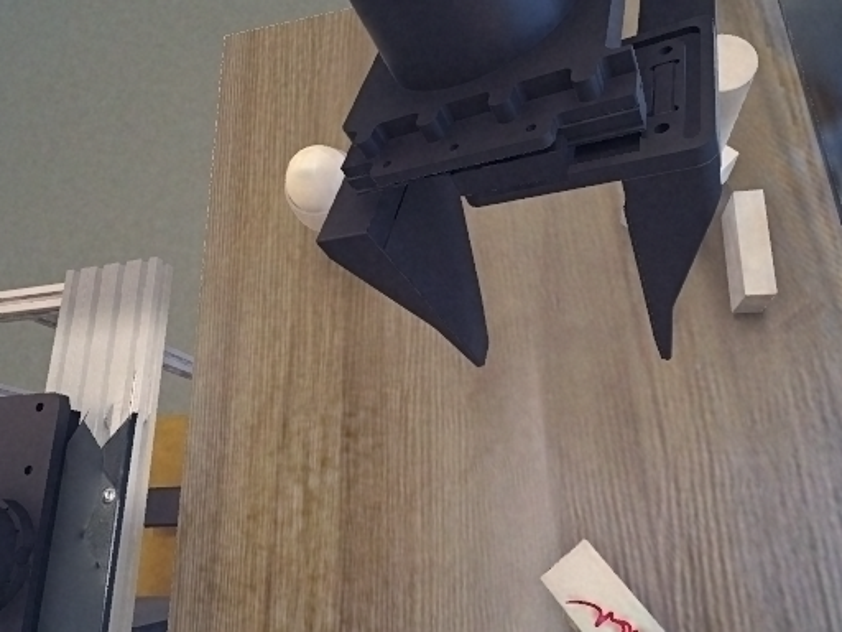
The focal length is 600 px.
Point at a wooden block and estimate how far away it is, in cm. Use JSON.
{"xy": [760, 285], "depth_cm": 31.1}
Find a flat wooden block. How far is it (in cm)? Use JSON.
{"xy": [609, 604], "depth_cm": 26.7}
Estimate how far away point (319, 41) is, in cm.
47.6
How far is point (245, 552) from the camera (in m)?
0.360
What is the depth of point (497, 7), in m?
0.140
